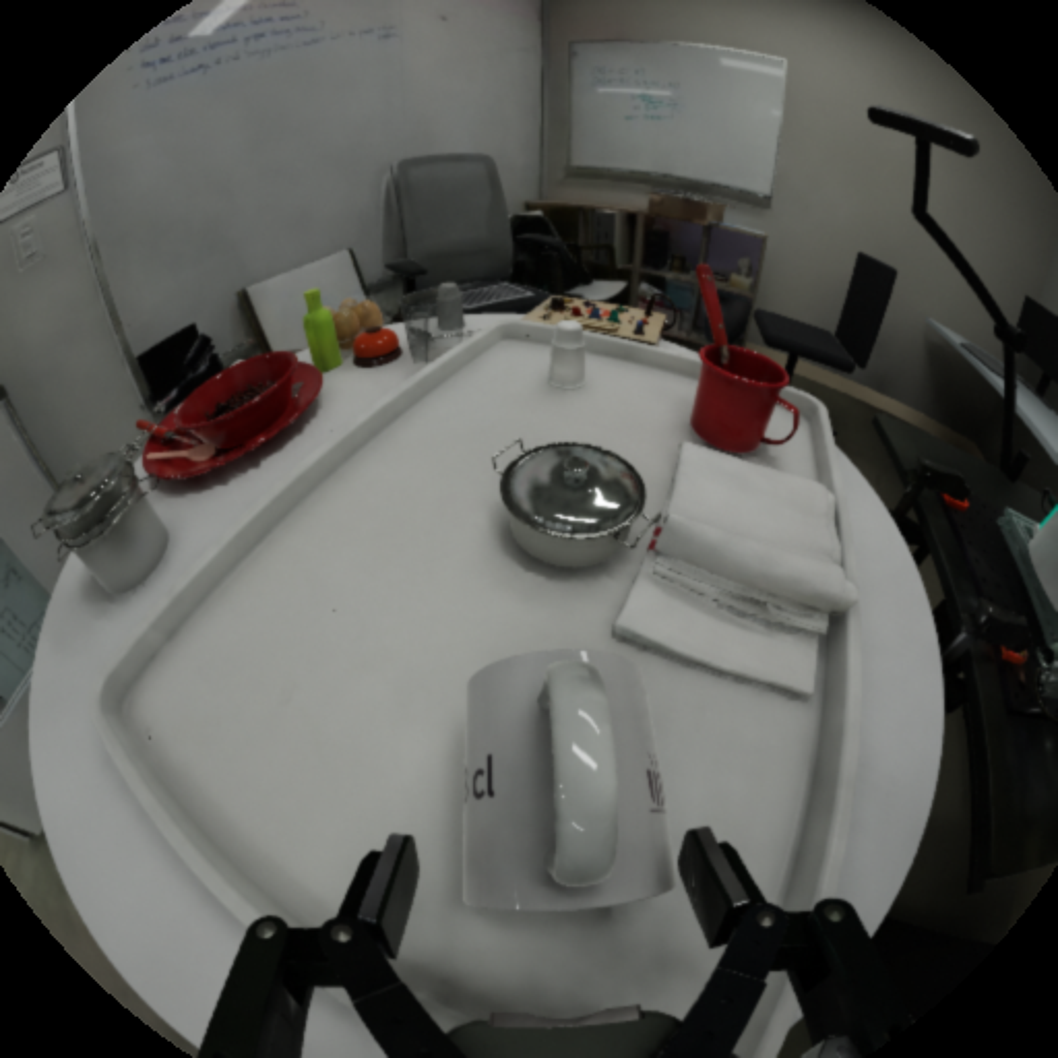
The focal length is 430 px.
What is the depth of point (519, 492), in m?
0.280
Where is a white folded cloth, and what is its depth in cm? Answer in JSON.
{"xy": [763, 556], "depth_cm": 24.5}
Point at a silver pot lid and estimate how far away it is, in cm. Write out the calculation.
Pixel: (575, 486)
Edge pixels: (504, 491), (642, 491)
Apparent size = 642 - 504 = 138 px
True size ≈ 9.4 cm
Distance from the camera = focal length × true size / apparent size = 430 × 9.4 / 138 = 29.3 cm
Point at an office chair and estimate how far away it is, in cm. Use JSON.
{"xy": [439, 232], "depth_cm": 140.1}
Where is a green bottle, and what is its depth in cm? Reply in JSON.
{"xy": [315, 323], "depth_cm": 46.9}
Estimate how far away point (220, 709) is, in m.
0.205
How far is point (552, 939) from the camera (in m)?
0.135
